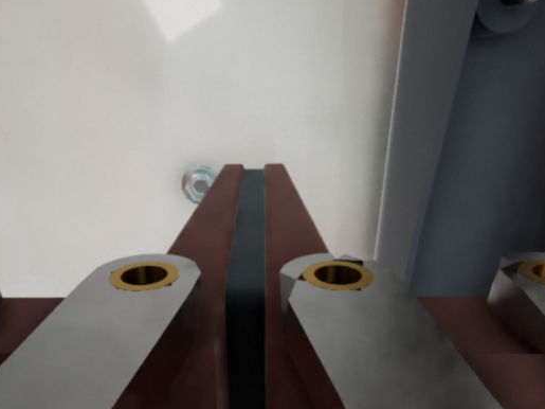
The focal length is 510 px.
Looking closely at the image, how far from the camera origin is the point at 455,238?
183mm

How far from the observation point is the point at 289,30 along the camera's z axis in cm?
17.0

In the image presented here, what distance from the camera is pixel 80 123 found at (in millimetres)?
168

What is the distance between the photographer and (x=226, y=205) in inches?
3.15

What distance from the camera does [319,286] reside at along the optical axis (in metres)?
0.04

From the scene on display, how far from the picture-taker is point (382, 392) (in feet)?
0.09

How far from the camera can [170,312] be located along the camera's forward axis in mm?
36
